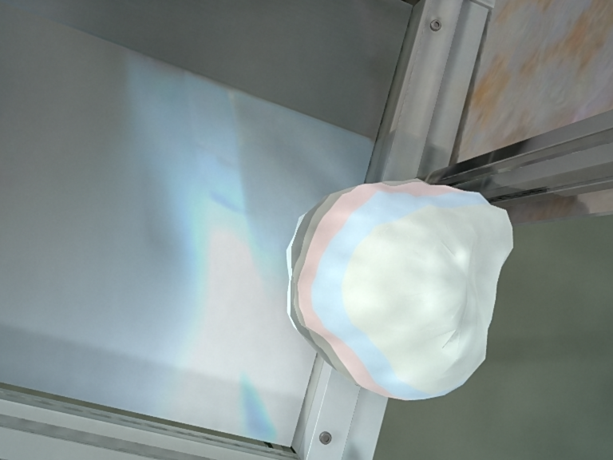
1. Let me know how far beyond point [558, 85] point [565, 440] sits along the viewing direction. (in feet)
Approx. 3.3ft.
2. does point [606, 406] exceed 2ft in distance from the camera
Yep.
3. I'd like to know which is nearer the camera: point [400, 425] or point [524, 39].
Point [524, 39].
